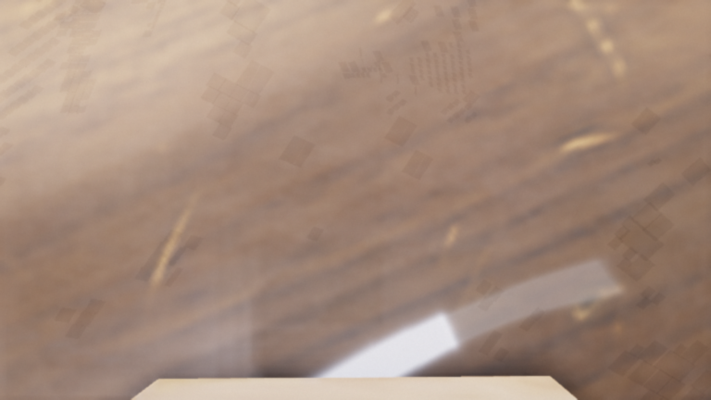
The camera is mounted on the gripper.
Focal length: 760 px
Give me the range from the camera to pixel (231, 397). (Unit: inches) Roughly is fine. roughly 4 in
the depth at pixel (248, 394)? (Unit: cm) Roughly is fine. roughly 9 cm
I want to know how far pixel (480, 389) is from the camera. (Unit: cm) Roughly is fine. roughly 9 cm
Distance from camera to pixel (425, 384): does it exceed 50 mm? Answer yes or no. yes
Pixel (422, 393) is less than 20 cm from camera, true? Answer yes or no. yes
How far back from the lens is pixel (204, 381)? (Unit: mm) roughly 99 mm
